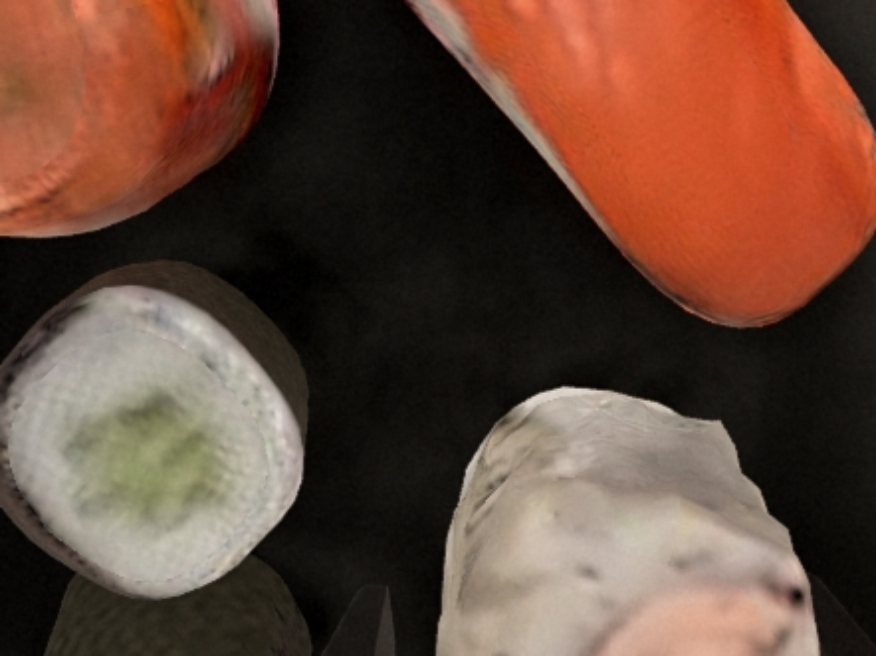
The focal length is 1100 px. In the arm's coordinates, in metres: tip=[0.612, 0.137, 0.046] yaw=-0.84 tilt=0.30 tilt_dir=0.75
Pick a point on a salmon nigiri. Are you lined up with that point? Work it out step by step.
Salmon nigiri: at (791, 167)
Where the gripper would land: (575, 534)
Offset right in the image ≈ 0.018 m
Offset up in the image ≈ 0.054 m
Image right, in the arm's axes = (cos(yaw), sin(yaw)) = (cos(-0.84), sin(-0.84)) = (0.667, -0.745)
Image up, in the arm's axes = (-sin(yaw), cos(yaw)) = (0.745, 0.667)
Move = offset right · image right + offset up · image up = 0.018 · (0.667, -0.745) + 0.054 · (0.745, 0.667) = (0.052, 0.023) m
New position = tip + move = (0.612, 0.137) + (0.052, 0.023) = (0.664, 0.160) m
Distance to move = √(0.052² + 0.023²) = 0.057 m
Lined up (within 0.02 m)? 0.057 ≥ 0.02, so no
